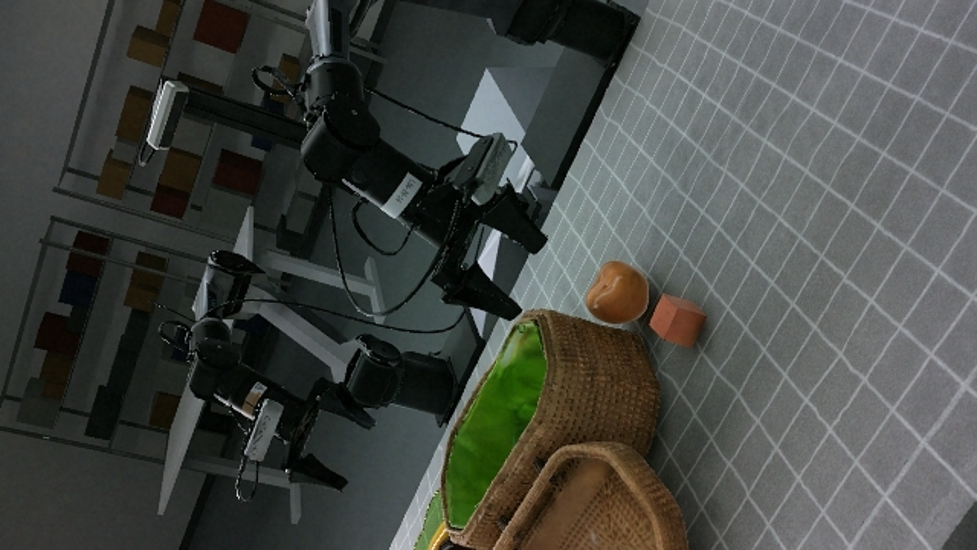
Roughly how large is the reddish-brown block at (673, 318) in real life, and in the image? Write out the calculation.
Real span ≈ 4.8 cm
Endpoints: (655, 310), (700, 331)
Span in the image = √((700 - 655)² + (331 - 310)²) = 50 px
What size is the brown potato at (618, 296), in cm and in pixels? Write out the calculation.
Real span ≈ 6.6 cm
Endpoints: (605, 322), (634, 267)
Span in the image = √((634 - 605)² + (322 - 267)²) = 62 px
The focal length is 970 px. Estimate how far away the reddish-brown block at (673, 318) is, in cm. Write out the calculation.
Distance = focal length × real span / span in the image = 970 × 4.8 / 50 = 93.1 cm
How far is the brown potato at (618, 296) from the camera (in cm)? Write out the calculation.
Distance = focal length × real span / span in the image = 970 × 6.6 / 62 = 103.3 cm
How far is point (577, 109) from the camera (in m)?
1.354
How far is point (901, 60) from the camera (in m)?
0.785
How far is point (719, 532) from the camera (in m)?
0.826
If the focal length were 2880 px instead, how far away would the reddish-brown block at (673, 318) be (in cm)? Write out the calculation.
Distance = focal length × real span / span in the image = 2880 × 4.8 / 50 = 276.5 cm
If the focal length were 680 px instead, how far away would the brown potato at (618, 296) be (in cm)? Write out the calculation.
Distance = focal length × real span / span in the image = 680 × 6.6 / 62 = 72.4 cm
